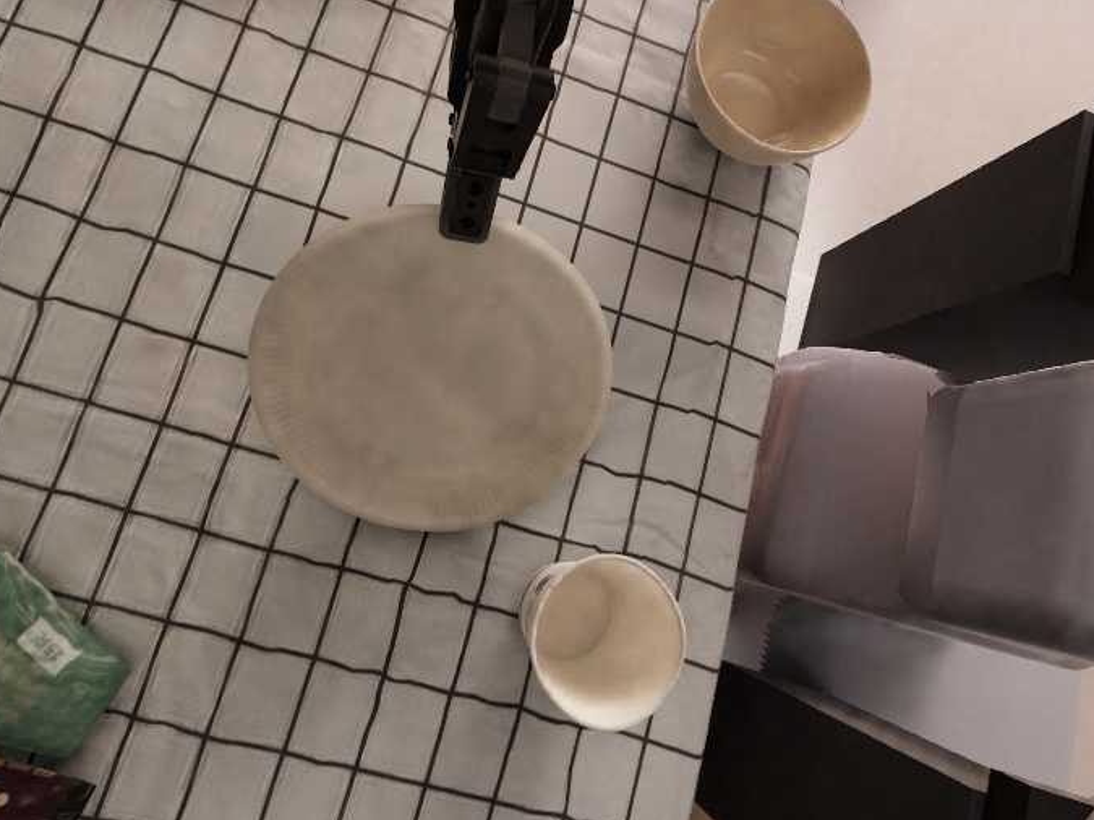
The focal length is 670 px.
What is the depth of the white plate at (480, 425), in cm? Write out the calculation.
Actual size ≈ 17.7 cm
Edges: (249, 334), (607, 401)
Size in the image = √((607 - 249)² + (401 - 334)²) = 364 px
Depth = focal length · actual size / size in the image = 670 · 17.7 / 364 = 32.6 cm
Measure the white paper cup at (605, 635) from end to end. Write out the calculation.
Actual size ≈ 7.6 cm
Edges: (583, 559), (632, 727)
Size in the image = √((632 - 583)² + (727 - 559)²) = 175 px
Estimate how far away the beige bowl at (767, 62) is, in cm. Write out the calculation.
Actual size ≈ 11.9 cm
Edges: (685, 70), (871, 70)
Size in the image = 871 - 685 = 186 px
Depth = focal length · actual size / size in the image = 670 · 11.9 / 186 = 42.9 cm
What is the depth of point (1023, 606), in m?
0.466
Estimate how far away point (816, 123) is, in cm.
44.2
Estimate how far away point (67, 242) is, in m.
0.363
